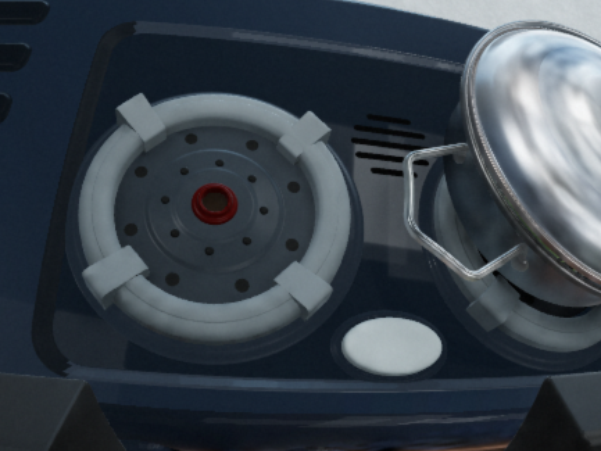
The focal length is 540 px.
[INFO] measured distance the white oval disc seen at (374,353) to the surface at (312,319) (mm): 19
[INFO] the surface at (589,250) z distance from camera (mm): 118
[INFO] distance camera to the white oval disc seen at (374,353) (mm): 143
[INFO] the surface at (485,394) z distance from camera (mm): 145
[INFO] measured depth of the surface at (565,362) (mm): 155
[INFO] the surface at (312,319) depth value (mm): 147
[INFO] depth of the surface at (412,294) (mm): 158
